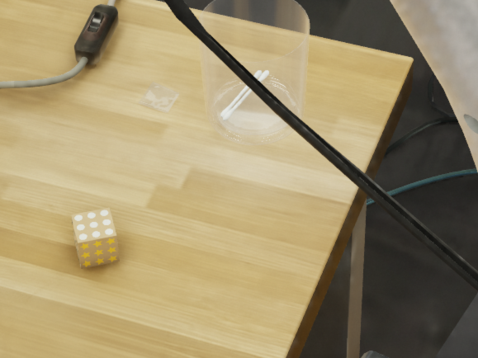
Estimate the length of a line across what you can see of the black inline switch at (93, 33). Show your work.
True size ≈ 2.5 cm
Edges: (83, 28), (109, 41)
Size in the image = √((109 - 83)² + (41 - 28)²) = 29 px
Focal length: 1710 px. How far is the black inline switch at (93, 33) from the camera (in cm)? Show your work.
Distance = focal length · true size / size in the image = 1710 · 2.5 / 29 = 147.4 cm
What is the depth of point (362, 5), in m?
2.635
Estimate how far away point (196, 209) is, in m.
1.321
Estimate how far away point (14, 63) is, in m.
1.445
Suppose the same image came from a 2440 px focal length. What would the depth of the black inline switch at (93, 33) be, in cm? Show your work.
Distance = focal length · true size / size in the image = 2440 · 2.5 / 29 = 210.3 cm
